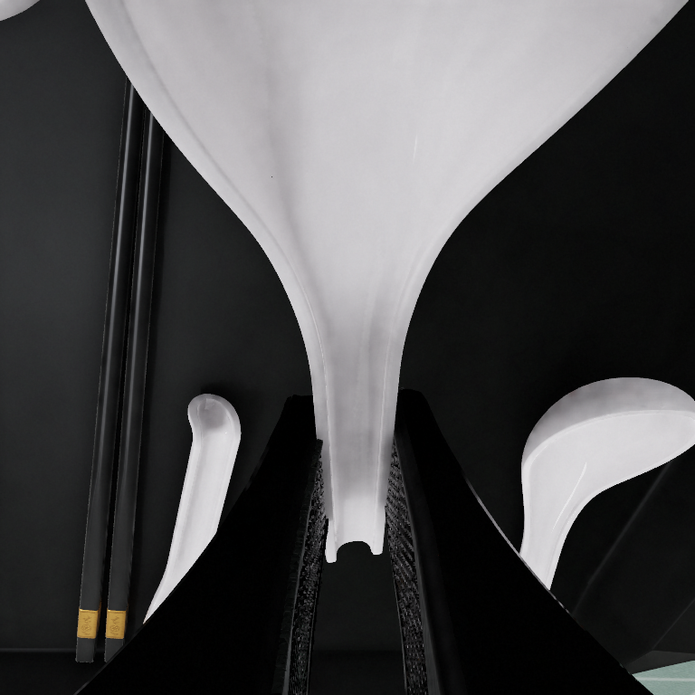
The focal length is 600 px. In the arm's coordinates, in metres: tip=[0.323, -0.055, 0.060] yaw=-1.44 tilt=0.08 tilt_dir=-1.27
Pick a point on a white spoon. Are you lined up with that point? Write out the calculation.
White spoon: at (652, 424)
Where the gripper would land: (339, 313)
Error right in the image ≈ 0.082 m
Error up in the image ≈ -0.028 m
Image right, in the arm's axes = (cos(yaw), sin(yaw)) = (cos(-1.44), sin(-1.44)) = (0.130, -0.991)
Image up, in the arm's axes = (-sin(yaw), cos(yaw)) = (0.991, 0.130)
Move = error right × image right + error up × image up = 0.082 × (0.130, -0.991) + (-0.028) × (0.991, 0.130) = (-0.017, -0.085) m
Goal = tip + move = (0.323, -0.055) + (-0.017, -0.085) = (0.306, -0.140) m
Distance to move = √((-0.017)² + (-0.085)²) = 0.087 m
Lined up (within 0.02 m)? 0.087 ≥ 0.02, so no
